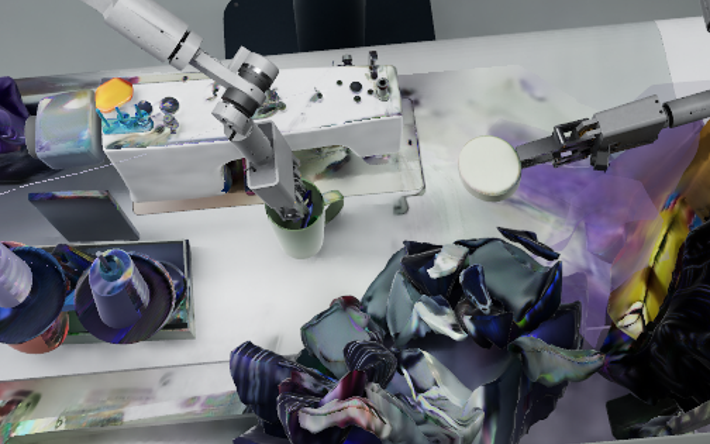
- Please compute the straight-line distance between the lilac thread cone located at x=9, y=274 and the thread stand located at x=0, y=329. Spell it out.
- twelve centimetres
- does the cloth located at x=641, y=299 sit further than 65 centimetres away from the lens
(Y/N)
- Y
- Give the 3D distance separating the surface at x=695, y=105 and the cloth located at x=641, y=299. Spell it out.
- thirty centimetres
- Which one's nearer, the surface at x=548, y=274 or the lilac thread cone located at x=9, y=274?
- the lilac thread cone located at x=9, y=274
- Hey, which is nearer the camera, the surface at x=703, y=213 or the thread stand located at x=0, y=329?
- the thread stand located at x=0, y=329
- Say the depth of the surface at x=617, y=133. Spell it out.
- one hundred thirty-five centimetres
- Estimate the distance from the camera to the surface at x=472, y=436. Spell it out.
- one hundred twenty-four centimetres
